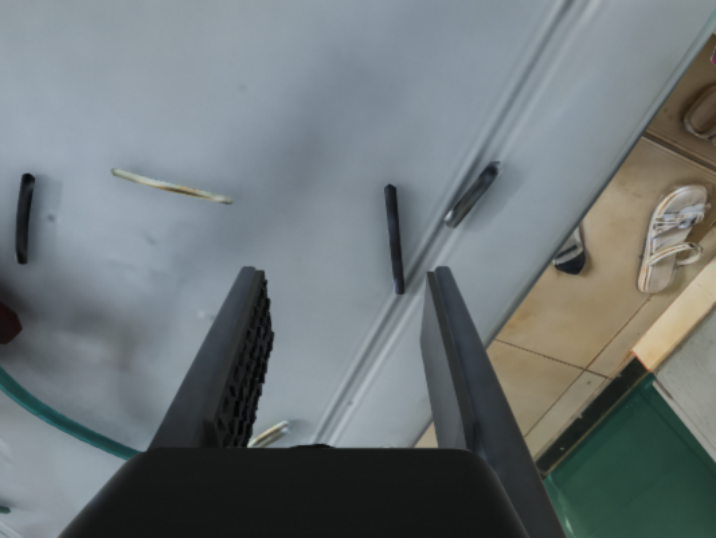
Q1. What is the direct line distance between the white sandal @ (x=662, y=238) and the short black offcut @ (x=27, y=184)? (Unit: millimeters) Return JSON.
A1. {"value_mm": 1090}

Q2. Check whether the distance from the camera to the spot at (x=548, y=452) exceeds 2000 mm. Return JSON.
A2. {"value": false}

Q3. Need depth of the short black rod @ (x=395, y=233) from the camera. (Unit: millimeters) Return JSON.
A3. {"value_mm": 170}

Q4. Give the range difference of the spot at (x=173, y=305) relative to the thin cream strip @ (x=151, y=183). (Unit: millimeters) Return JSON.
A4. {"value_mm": 30}

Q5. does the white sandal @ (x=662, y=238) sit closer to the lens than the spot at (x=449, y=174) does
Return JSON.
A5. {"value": false}

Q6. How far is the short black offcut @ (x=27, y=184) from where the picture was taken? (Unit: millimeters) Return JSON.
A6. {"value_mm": 157}

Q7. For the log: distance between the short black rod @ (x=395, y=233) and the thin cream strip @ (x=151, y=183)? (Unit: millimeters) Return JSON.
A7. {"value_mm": 89}

